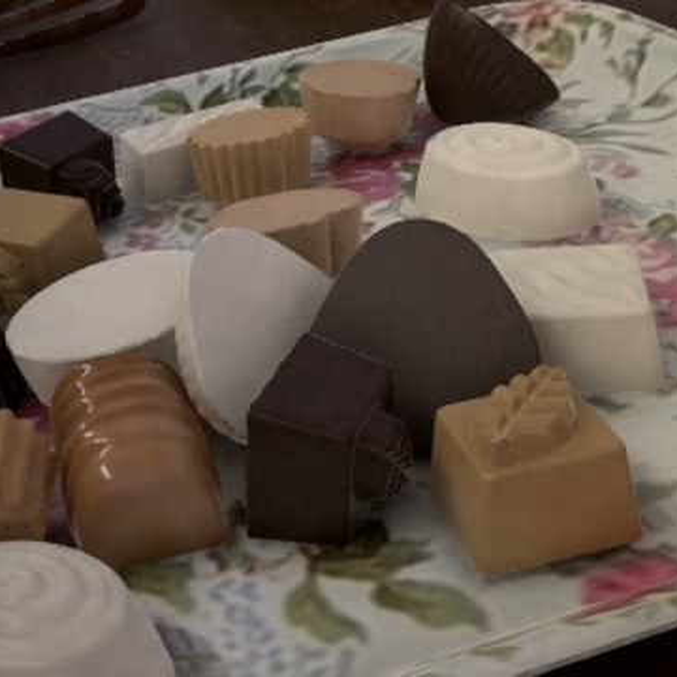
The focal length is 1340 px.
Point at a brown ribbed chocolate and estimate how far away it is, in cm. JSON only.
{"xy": [143, 486], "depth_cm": 17.8}
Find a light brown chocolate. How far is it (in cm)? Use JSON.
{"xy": [360, 119], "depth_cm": 28.9}
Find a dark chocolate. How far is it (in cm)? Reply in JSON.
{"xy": [299, 486], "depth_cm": 17.6}
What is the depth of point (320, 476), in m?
0.174
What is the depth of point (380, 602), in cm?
17.0
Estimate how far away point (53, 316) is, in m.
0.220
